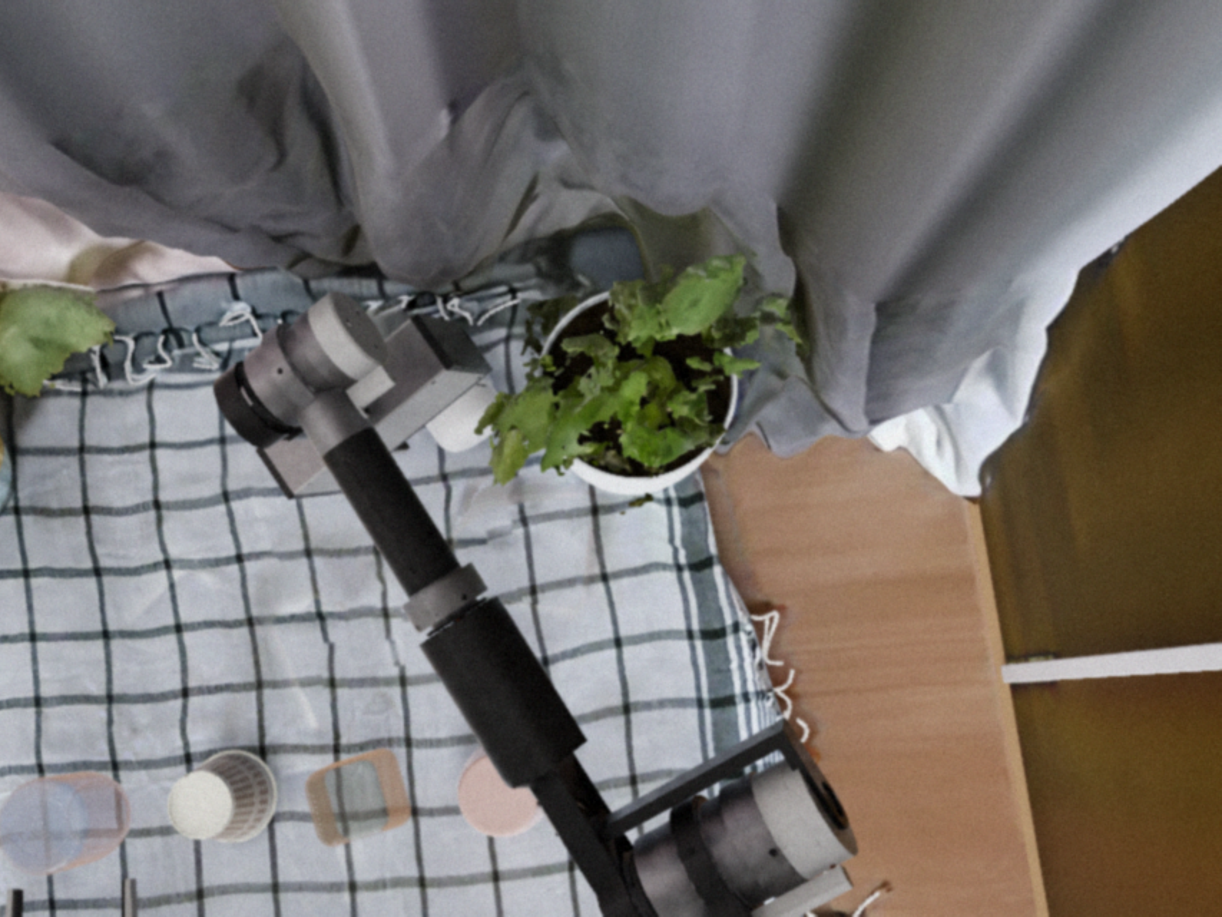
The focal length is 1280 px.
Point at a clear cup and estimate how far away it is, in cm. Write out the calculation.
Position in the image: (60, 830)
Opposite edges: (52, 776), (78, 866)
Span in pixels = sqrt((78 - 52)^2 + (866 - 776)^2) = 94 px
True span ≈ 7.1 cm
Distance = focal length * true span / span in pixels = 1280 * 7.1 / 94 = 96.7 cm
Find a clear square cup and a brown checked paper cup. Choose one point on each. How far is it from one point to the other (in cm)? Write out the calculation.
Clear square cup: at (358, 797), depth ≈ 95.1 cm
Brown checked paper cup: at (229, 803), depth ≈ 95.9 cm
Offset in the image plane ≈ 9.8 cm
Depth offset = 95.9 - 95.1 = 0.8 cm
Total distance = sqrt(offset in the image plane^2 + depth offset^2) = sqrt(9.8^2 + 0.8^2) = 9.8 cm
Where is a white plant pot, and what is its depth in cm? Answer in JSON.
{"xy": [593, 384], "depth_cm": 86.7}
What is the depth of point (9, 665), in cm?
108.3
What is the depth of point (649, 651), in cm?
104.6
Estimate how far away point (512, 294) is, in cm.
109.1
